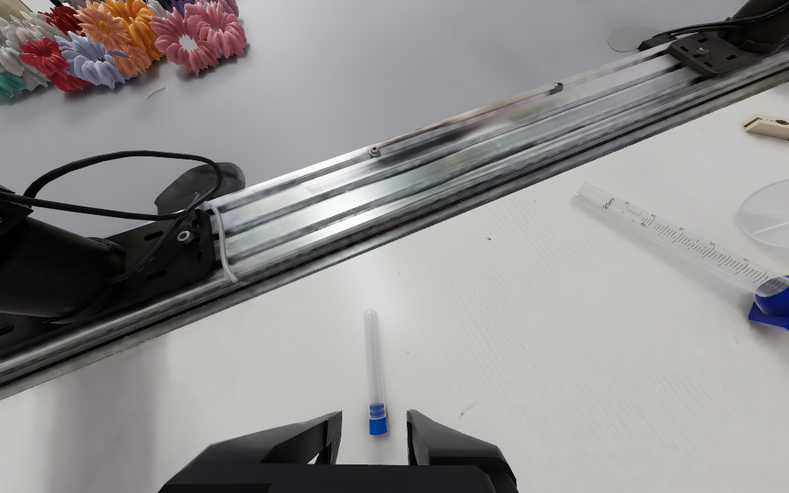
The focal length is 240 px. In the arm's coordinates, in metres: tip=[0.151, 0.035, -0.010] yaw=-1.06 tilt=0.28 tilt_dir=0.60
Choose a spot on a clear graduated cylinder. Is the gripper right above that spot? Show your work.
Clear graduated cylinder: at (704, 253)
Where the gripper would land: (380, 405)
Error right in the picture ≈ 0.259 m
Error up in the picture ≈ 0.107 m
Picture right, in the arm's axes = (cos(yaw), sin(yaw)) = (cos(-1.06), sin(-1.06)) = (0.489, -0.872)
Picture up, in the arm's axes = (-sin(yaw), cos(yaw)) = (0.872, 0.489)
Move = error right × picture right + error up × picture up = 0.259 × (0.489, -0.872) + 0.107 × (0.872, 0.489) = (0.220, -0.174) m
Goal = tip + move = (0.151, 0.035) + (0.220, -0.174) = (0.371, -0.139) m
Length of the move = √(0.220² + (-0.174)²) = 0.280 m
Lined up (within 0.02 m)? 0.280 ≥ 0.02, so no
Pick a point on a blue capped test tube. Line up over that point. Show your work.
Blue capped test tube: at (369, 320)
Where the gripper would land: (380, 405)
Error right in the picture ≈ -0.011 m
Error up in the picture ≈ 0.058 m
Picture right, in the arm's axes = (cos(yaw), sin(yaw)) = (cos(-1.06), sin(-1.06)) = (0.489, -0.872)
Picture up, in the arm's axes = (-sin(yaw), cos(yaw)) = (0.872, 0.489)
Move = error right × picture right + error up × picture up = -0.011 × (0.489, -0.872) + 0.058 × (0.872, 0.489) = (0.045, 0.038) m
Goal = tip + move = (0.151, 0.035) + (0.045, 0.038) = (0.196, 0.073) m
Length of the move = √(0.045² + 0.038²) = 0.059 m
Lined up to begin with (within 0.02 m)? 0.059 ≥ 0.02, so no
